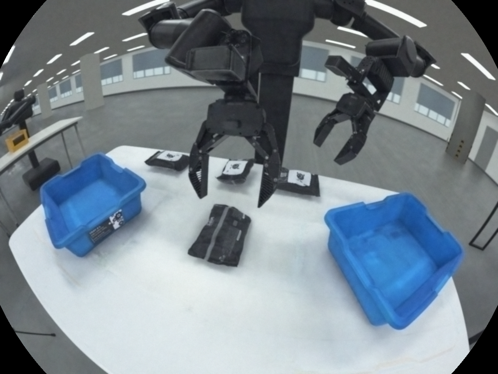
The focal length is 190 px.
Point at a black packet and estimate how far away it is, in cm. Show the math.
Pixel: (225, 246)
Edge pixels: (202, 227), (244, 242)
Size in pixels = √((244 − 202)² + (242 − 227)²) = 45 px
Real size ≈ 7.8 cm
Distance = focal length × real size / size in pixels = 190 × 7.8 / 45 = 32.9 cm
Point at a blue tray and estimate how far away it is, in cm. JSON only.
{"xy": [400, 248], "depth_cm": 32.6}
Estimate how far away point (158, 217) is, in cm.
38.2
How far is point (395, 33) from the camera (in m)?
0.350
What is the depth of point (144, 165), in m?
0.559
